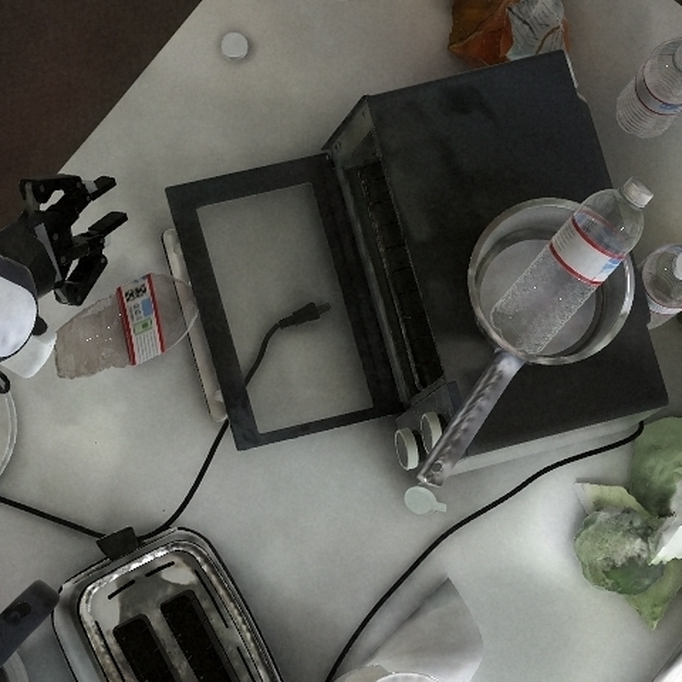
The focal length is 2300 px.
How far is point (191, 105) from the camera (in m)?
2.395
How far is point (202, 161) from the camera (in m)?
2.386
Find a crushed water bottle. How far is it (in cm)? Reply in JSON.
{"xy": [161, 304], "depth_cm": 230.9}
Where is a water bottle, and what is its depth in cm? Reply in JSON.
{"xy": [564, 266], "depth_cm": 206.4}
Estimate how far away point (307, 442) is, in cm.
234.3
